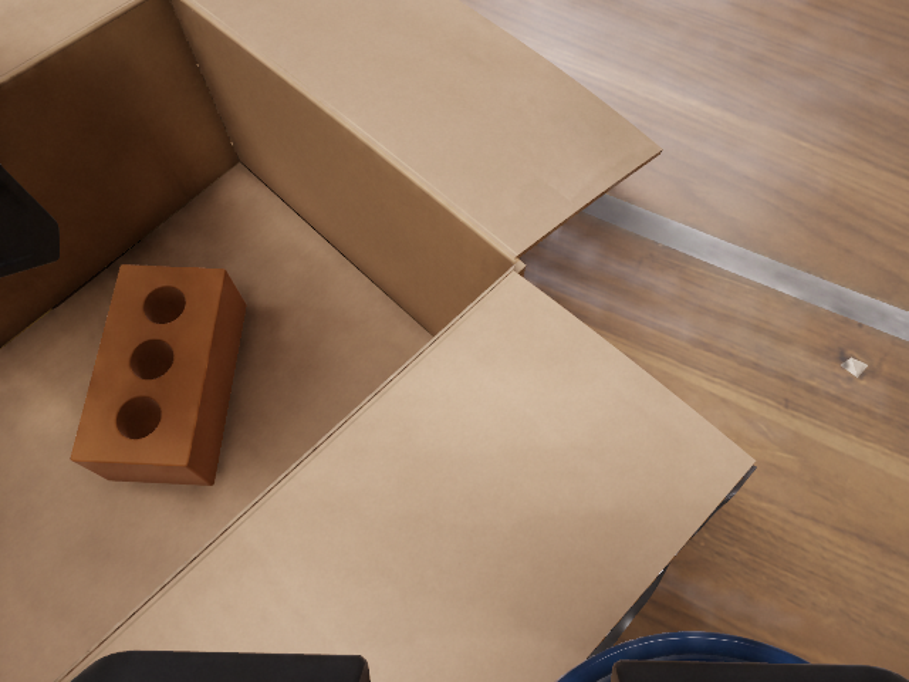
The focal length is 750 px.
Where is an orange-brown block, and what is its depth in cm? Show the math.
Location: (158, 374)
Edge pixels: (140, 481), (179, 267)
Apparent size = √((179 − 140)² + (481 − 267)²) = 218 px
Actual size ≈ 10.4 cm
Depth = focal length × actual size ÷ apparent size = 750 × 10.4 ÷ 218 = 35.8 cm
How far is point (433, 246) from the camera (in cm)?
31.4
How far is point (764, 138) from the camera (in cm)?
45.7
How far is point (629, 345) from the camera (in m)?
0.40
